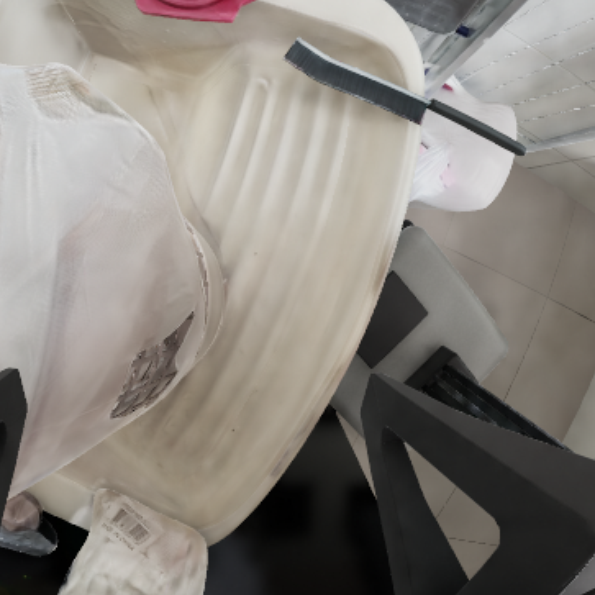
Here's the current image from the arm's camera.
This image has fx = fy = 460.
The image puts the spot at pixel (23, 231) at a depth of 0.132 metres.
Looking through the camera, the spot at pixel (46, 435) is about 0.161 metres away.
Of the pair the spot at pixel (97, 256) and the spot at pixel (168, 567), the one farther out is the spot at pixel (168, 567).
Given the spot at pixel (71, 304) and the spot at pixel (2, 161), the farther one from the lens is the spot at pixel (71, 304).
